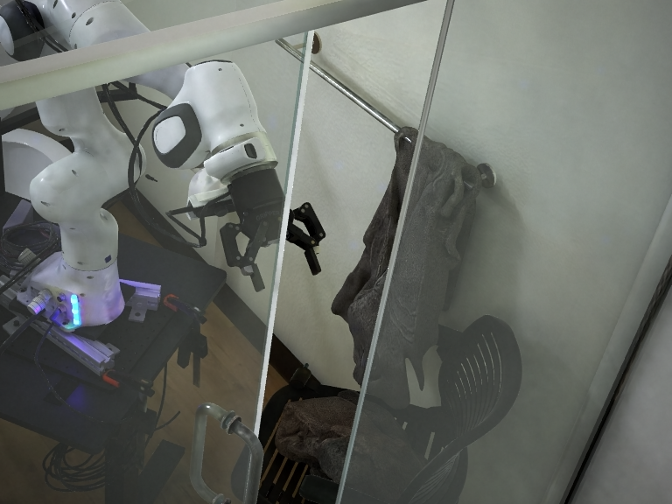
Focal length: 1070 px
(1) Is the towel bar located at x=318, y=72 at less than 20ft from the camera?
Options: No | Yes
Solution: Yes
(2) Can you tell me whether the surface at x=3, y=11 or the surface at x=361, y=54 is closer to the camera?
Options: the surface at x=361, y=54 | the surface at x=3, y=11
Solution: the surface at x=3, y=11
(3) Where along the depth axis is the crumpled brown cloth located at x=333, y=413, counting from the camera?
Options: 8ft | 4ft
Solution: 8ft
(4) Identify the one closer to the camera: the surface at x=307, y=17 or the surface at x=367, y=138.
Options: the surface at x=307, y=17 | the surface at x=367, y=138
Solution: the surface at x=307, y=17
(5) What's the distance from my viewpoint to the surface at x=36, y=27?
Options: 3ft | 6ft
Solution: 6ft
